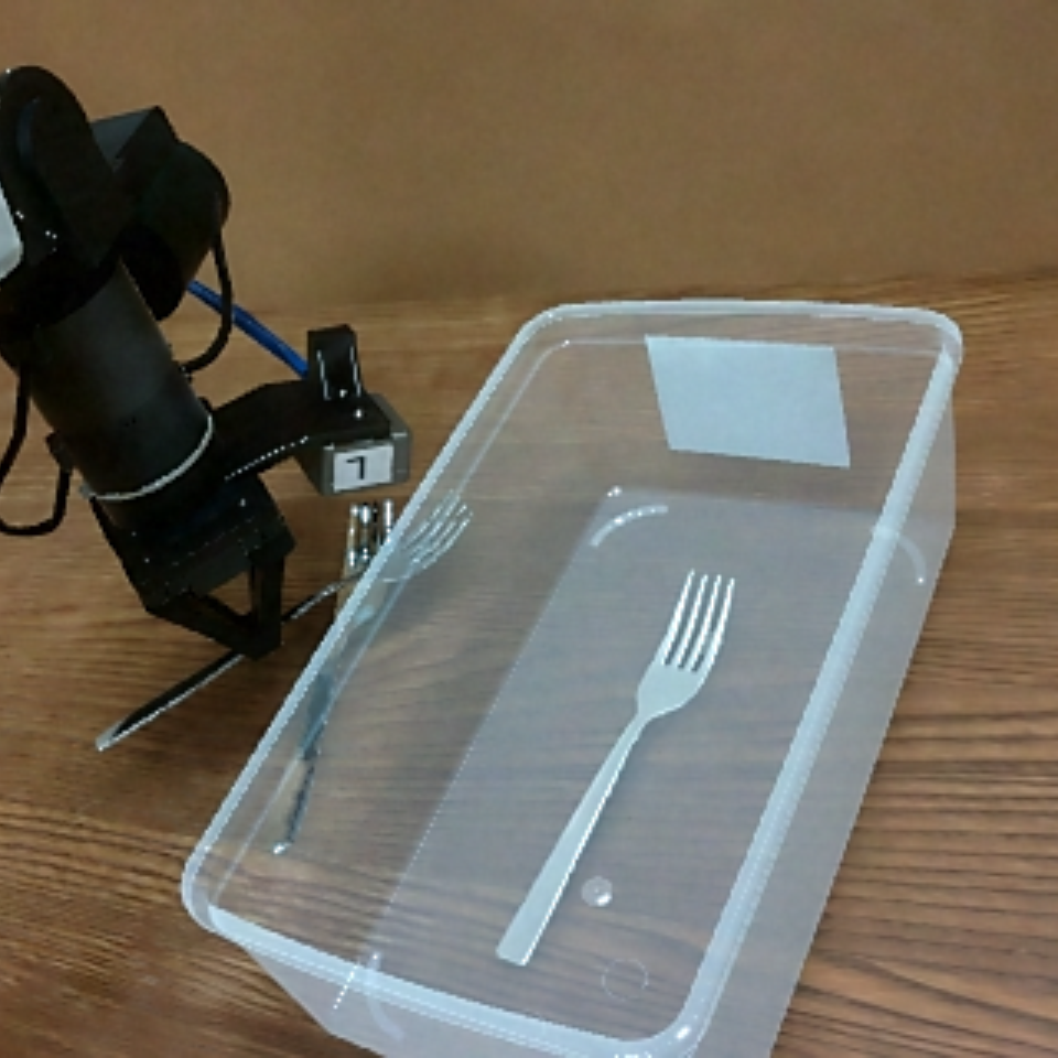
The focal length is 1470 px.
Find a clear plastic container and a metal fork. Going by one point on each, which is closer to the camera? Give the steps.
Clear plastic container: pixel (669, 930), depth ≈ 51.6 cm
Metal fork: pixel (127, 725), depth ≈ 66.2 cm
Compare the depths: 51.6 < 66.2
Closer: clear plastic container
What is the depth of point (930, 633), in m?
0.567
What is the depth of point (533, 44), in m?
0.716
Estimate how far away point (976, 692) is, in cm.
54.1
